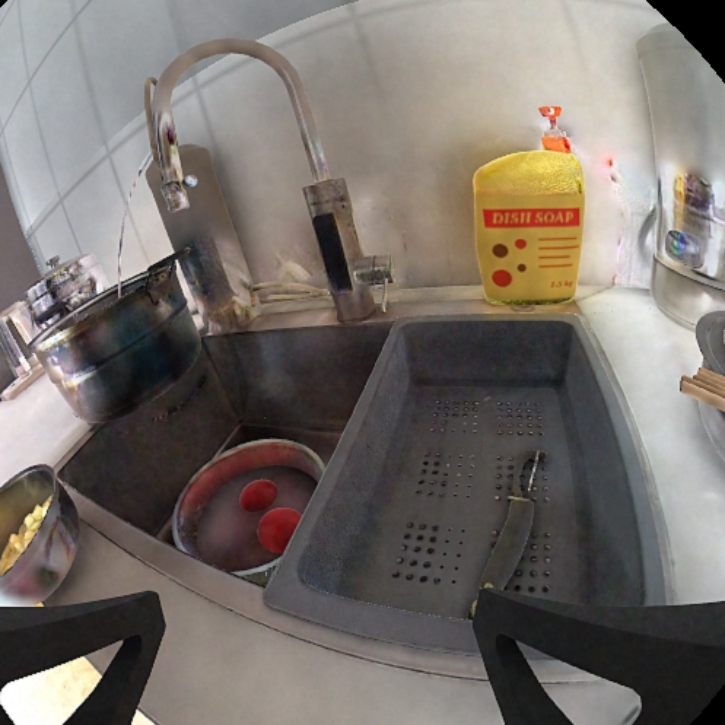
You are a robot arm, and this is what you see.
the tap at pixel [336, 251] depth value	42.1 cm
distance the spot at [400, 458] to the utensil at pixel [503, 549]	15.7 cm
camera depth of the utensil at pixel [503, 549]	22.8 cm
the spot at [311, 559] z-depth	20.2 cm
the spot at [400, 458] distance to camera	36.1 cm
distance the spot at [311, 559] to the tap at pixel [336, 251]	35.0 cm
